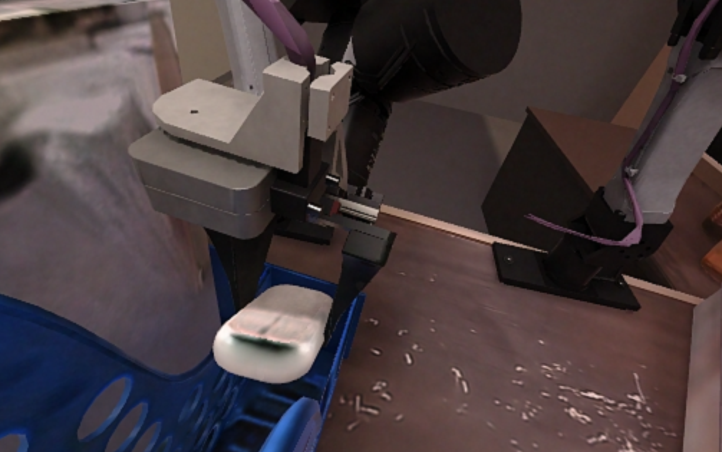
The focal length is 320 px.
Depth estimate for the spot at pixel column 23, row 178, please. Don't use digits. one hundred eighteen millimetres
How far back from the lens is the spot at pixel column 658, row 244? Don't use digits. three hundred eighty-seven millimetres
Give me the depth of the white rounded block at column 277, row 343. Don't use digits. one hundred ninety-two millimetres
